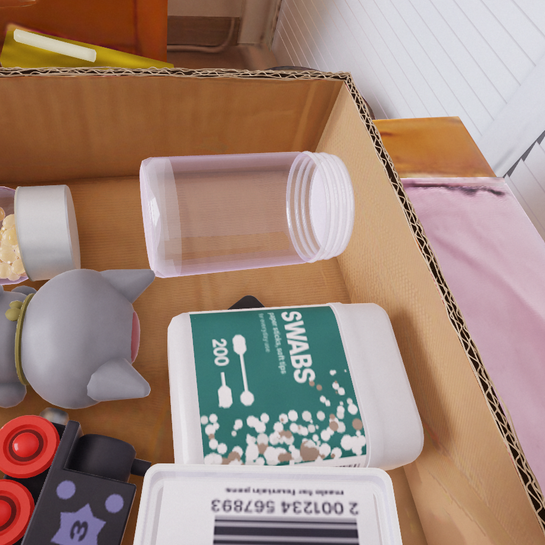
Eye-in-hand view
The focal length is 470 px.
### Estimate the distance between the camera and the black toy train car near (74, 532).
(A) 0.139 m (B) 0.081 m
(A)

### Estimate the distance between the camera and the clear plastic jar near (249, 208).
(A) 0.396 m (B) 0.800 m (C) 0.196 m
(C)

### Estimate the distance between the camera and the gray cat figurine near (13, 333).
(A) 0.251 m (B) 0.163 m
(B)

### Estimate the distance between the camera and point (458, 510).
(A) 1.246 m (B) 0.326 m (C) 0.167 m (D) 0.638 m
(C)

### Estimate the distance between the camera and point (396, 273).
(A) 0.080 m (B) 0.126 m (C) 0.315 m (D) 0.199 m
(D)

